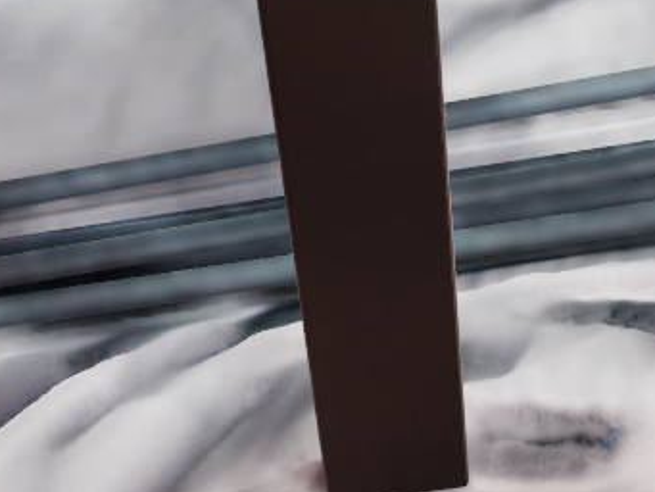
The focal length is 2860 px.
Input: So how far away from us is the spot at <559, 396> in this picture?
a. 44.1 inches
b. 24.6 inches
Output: a. 44.1 inches
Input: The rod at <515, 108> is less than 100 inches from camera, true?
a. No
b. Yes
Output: b. Yes
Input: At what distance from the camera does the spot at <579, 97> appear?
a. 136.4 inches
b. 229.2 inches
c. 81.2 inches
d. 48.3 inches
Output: d. 48.3 inches
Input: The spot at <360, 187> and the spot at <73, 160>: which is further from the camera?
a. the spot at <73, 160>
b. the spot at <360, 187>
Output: a. the spot at <73, 160>
